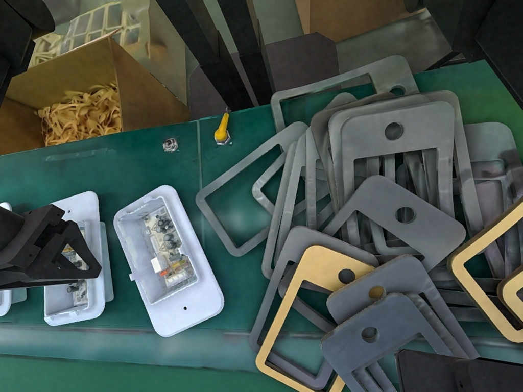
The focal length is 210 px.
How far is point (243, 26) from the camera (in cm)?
38.9
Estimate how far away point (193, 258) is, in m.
0.258
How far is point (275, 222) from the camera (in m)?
0.252
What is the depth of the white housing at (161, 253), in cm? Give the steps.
Physical span ≈ 17.6 cm
Endpoints: (137, 200), (194, 325)
Apparent span = √((194 - 137)² + (325 - 200)²) = 137 px
Depth = focal length × physical span / apparent span = 210 × 17.6 / 137 = 27.0 cm
